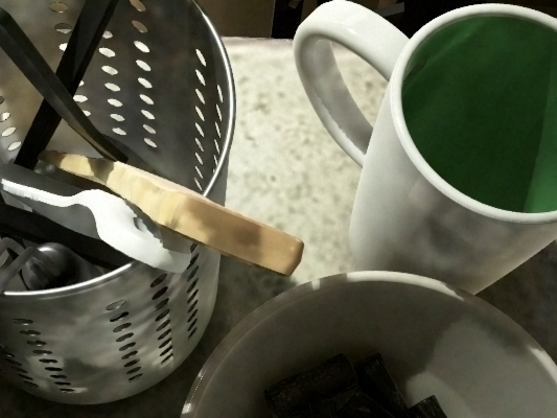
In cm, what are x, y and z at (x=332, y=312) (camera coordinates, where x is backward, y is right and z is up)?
(-41.0, 2.2, -4.2)

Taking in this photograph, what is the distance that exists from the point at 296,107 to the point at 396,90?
0.537 feet

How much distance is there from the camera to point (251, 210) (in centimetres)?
47.9

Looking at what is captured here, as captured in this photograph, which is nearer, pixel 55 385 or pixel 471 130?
pixel 55 385

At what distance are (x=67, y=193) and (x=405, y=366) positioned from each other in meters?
0.162

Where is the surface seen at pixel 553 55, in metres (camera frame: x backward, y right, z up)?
(-0.368, 0.100, 0.055)

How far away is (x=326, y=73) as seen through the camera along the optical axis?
0.413m

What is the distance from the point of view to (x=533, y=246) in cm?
35.6

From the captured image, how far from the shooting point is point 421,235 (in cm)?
36.8

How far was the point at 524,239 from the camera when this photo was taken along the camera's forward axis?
0.344 meters

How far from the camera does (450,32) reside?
0.361 meters

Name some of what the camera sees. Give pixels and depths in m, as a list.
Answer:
- white spatula (163, 248): 0.228 m
- wooden spoon (172, 200): 0.180 m
- black kitchen utensil (26, 52): 0.271 m
- white mug (497, 79): 0.395 m

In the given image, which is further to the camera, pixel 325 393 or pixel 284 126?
pixel 284 126

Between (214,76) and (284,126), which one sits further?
(284,126)

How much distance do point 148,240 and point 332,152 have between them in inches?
10.74

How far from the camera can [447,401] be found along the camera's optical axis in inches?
17.23

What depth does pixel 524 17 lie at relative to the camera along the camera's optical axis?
0.357 metres

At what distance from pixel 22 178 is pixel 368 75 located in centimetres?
19.8
